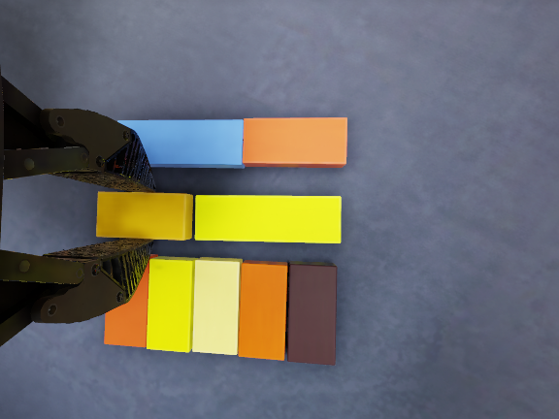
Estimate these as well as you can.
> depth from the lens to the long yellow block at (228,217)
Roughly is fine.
About 7 inches.
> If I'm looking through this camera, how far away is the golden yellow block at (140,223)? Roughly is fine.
About 7 inches.
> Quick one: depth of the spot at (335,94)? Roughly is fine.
About 8 inches.
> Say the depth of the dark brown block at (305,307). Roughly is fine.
About 7 inches.
